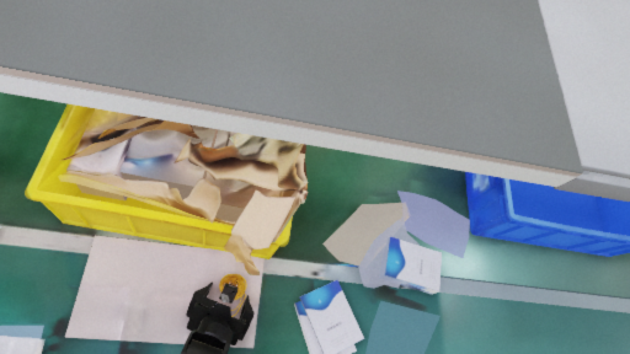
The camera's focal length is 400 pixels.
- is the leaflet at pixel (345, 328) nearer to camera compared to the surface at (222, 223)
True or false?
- false
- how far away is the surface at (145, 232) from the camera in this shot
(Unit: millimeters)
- about 851 millimeters
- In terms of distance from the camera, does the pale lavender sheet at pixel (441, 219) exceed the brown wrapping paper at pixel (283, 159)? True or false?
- true
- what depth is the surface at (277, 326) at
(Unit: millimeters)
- about 857 millimeters
